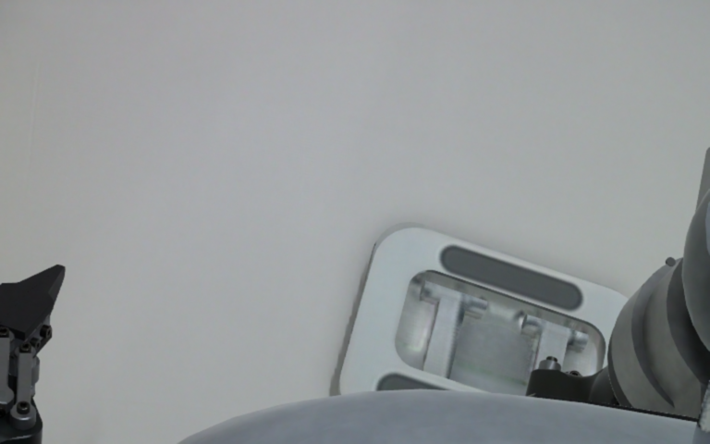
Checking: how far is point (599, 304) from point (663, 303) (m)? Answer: It's about 0.283 m.
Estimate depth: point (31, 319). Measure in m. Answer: Depth: 0.900 m.
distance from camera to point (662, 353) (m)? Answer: Depth: 0.839 m.
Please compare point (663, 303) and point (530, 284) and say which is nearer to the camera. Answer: Point (663, 303) is nearer.
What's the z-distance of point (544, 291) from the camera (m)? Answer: Roughly 1.115 m.
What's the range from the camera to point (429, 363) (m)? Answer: Its depth is about 1.087 m.
